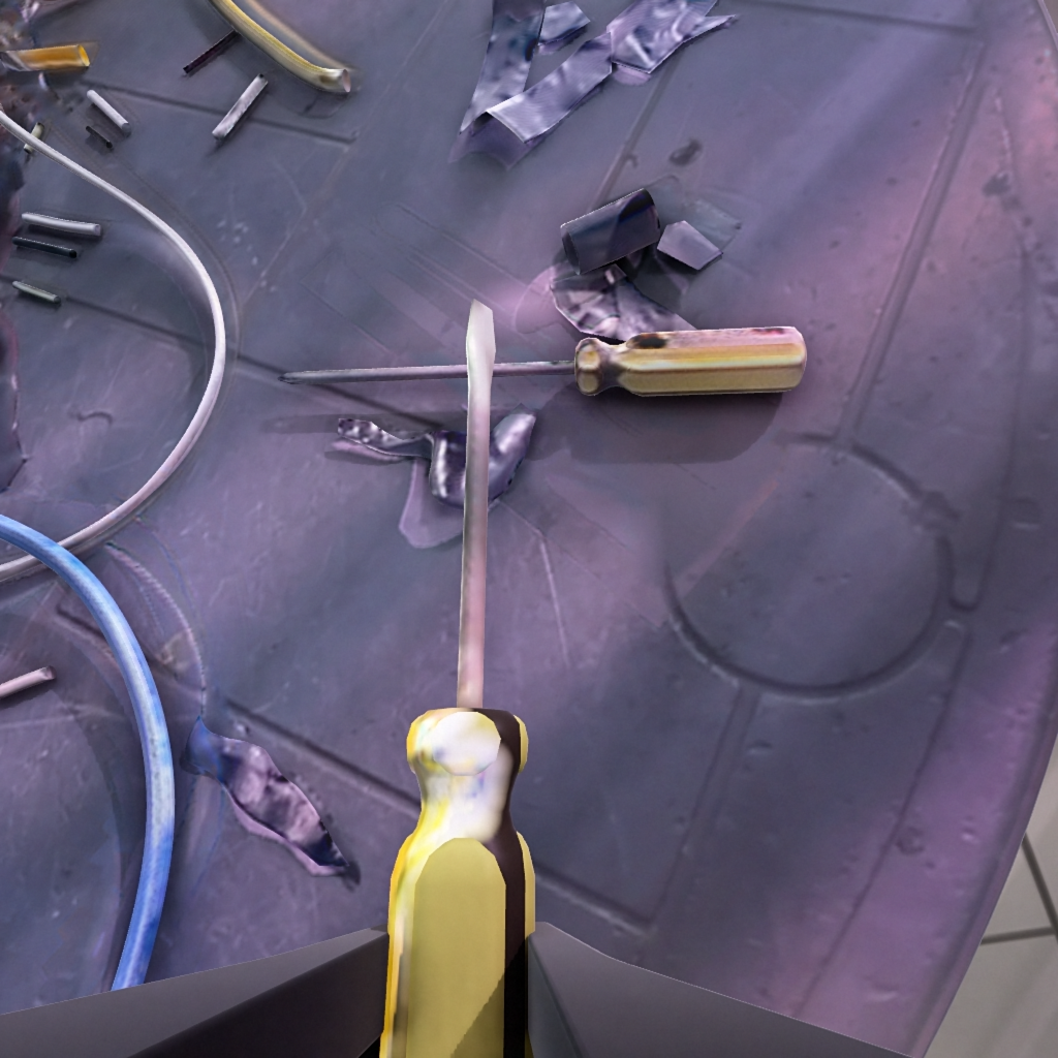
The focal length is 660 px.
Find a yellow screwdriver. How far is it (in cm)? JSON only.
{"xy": [711, 356], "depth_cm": 18.7}
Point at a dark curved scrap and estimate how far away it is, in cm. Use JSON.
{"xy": [625, 214], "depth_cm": 20.9}
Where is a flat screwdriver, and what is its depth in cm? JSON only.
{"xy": [465, 955], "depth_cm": 7.2}
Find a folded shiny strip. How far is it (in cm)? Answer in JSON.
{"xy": [521, 109], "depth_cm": 24.8}
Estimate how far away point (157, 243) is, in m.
0.255
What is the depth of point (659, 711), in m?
0.175
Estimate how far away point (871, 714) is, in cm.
16.8
